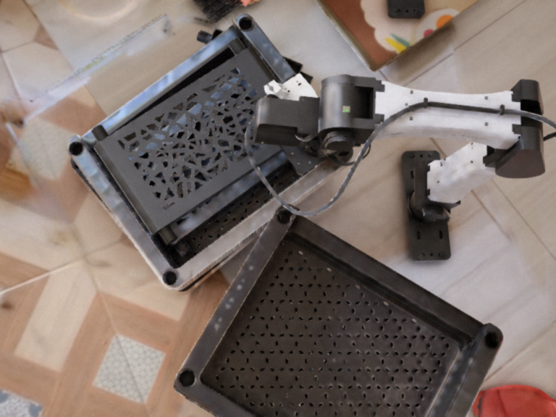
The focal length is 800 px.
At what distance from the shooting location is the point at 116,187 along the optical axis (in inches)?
49.64

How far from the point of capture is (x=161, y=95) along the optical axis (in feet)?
4.194

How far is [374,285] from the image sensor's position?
1144 mm

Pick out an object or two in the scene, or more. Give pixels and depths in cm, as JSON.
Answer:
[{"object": "hand brush", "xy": [216, 14], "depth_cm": 143.8}, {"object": "large black crate", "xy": [454, 363], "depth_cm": 113.6}, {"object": "black patterned panel", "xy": [190, 202], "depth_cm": 119.1}]

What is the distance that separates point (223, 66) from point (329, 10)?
0.350 m

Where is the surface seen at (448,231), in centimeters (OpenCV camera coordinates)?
(30.0, 4.0, 139.7)

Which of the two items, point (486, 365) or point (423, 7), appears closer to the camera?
point (486, 365)

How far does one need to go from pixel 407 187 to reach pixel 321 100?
0.479m

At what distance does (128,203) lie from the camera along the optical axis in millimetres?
1260

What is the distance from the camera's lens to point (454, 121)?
3.146 feet

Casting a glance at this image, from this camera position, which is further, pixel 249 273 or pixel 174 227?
pixel 174 227

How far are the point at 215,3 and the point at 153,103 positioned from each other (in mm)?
271

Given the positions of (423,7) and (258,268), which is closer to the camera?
(258,268)

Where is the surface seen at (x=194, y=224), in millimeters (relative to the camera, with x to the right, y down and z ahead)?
(-133, 25, 1264)

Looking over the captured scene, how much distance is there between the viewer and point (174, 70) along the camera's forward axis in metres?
1.282

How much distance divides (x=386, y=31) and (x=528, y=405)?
71.7cm

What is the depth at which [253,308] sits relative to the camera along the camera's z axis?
1124mm

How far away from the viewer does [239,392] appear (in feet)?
3.590
